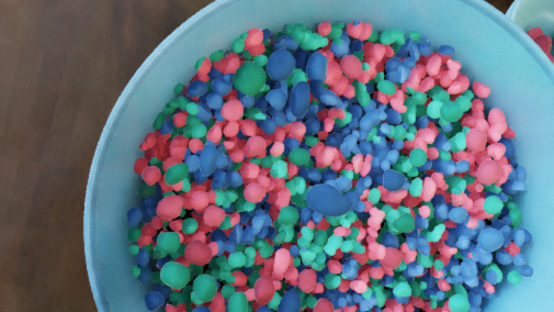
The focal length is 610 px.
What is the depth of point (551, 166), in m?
0.219
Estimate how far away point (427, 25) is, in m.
0.216
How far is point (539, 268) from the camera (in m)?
0.226
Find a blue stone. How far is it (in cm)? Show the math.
Position in the image: (301, 97)
Endpoints: (299, 81), (299, 117)
Apparent size = 117 - 81 = 36 px
Real size ≈ 1.3 cm
Distance = focal length * real size / apparent size = 610 * 1.3 / 36 = 22.0 cm
